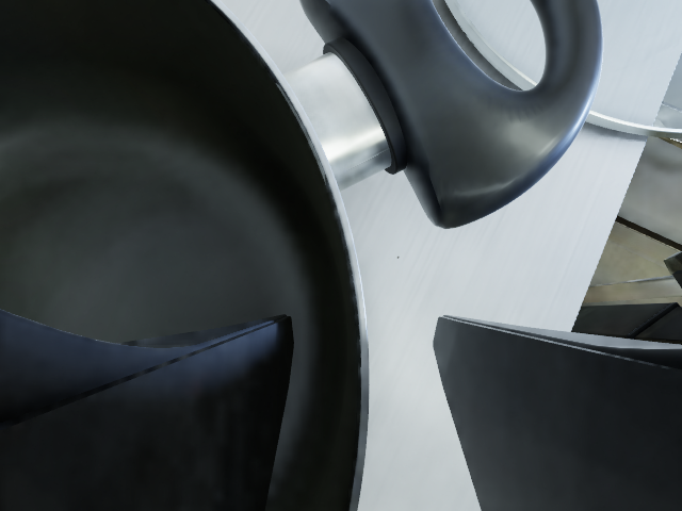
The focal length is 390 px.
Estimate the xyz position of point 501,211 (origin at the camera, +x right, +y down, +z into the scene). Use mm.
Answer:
(80, -22, 193)

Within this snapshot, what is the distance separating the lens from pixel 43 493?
2.1cm

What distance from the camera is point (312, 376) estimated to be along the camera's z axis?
17.0cm

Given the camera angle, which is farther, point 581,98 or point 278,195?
point 278,195

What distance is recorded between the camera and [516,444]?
2.42 inches

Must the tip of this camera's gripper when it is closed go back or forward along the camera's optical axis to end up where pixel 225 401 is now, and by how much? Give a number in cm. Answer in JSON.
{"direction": "back", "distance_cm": 5.6}

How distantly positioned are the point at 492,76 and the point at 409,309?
0.13 metres

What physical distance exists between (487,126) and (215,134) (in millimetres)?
135

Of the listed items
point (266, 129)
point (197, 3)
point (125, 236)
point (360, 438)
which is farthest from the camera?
point (125, 236)

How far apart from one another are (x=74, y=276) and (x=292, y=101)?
0.518ft

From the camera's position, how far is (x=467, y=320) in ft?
0.28

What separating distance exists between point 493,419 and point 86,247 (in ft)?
0.63

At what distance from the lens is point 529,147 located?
84mm

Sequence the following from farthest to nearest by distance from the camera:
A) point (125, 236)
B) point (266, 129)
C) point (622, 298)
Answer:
point (622, 298) > point (125, 236) > point (266, 129)

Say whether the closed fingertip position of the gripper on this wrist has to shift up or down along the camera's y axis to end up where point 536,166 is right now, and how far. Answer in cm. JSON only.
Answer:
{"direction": "up", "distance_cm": 4.0}

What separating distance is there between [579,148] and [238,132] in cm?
16.9

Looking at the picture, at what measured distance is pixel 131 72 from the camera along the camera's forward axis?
0.17 meters

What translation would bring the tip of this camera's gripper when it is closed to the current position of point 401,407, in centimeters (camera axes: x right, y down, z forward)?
(2.1, 4.9, 7.1)

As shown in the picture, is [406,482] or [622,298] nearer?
[406,482]

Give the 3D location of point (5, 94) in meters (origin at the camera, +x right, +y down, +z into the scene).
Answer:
(-0.151, -0.073, 0.174)

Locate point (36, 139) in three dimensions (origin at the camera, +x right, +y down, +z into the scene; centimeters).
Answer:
(-14.9, -5.6, 18.9)

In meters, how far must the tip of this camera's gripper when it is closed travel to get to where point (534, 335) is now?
0.06

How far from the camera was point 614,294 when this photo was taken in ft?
1.21

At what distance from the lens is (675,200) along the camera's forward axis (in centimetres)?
88.0

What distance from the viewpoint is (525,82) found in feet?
0.63

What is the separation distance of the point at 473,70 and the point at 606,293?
0.38 metres

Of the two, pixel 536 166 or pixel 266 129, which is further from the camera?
pixel 266 129
